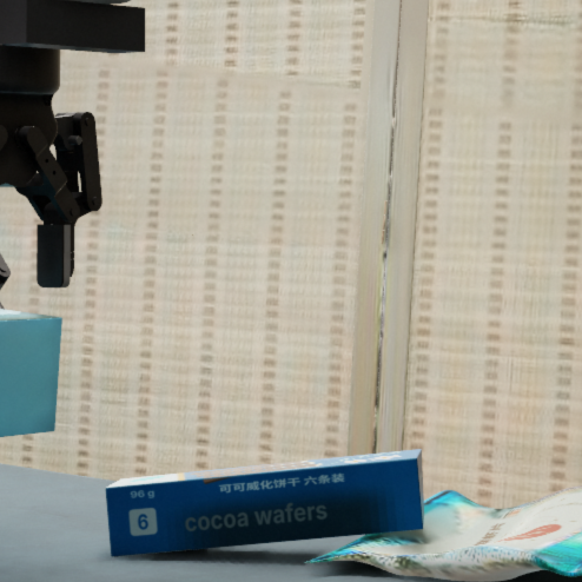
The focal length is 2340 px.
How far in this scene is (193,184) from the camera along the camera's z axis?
1.985 m

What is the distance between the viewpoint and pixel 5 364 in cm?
134.8

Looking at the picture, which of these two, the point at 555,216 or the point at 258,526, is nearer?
the point at 258,526

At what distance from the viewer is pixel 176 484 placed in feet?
4.996

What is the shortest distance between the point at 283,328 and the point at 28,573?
505mm

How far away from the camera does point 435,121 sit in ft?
6.052

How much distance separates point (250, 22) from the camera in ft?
6.418

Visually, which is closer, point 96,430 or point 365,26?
point 365,26

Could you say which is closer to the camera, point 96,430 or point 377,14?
point 377,14

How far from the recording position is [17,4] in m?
1.275

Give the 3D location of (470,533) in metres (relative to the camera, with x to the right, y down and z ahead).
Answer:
(0.118, 0.160, 1.541)

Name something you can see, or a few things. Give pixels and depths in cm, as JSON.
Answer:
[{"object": "blue cookie box", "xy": [371, 481], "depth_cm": 150.3}]

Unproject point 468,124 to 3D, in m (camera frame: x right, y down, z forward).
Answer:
(0.138, -0.130, 1.825)

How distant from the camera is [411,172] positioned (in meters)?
1.856

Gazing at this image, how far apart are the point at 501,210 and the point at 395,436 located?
0.663 ft

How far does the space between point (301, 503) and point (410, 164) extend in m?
0.429

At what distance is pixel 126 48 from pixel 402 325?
58.4cm

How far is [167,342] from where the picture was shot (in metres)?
1.995
